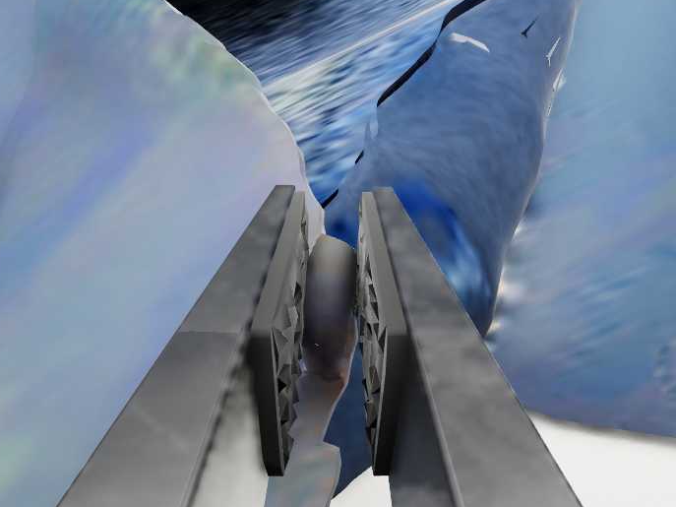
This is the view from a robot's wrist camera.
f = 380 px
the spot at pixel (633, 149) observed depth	30.4 cm
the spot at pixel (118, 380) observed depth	9.9 cm
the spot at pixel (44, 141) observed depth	13.2 cm
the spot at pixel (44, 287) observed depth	11.1 cm
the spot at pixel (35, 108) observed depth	13.8 cm
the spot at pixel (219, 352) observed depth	3.3 cm
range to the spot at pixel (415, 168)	17.7 cm
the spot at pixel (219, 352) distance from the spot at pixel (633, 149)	38.3 cm
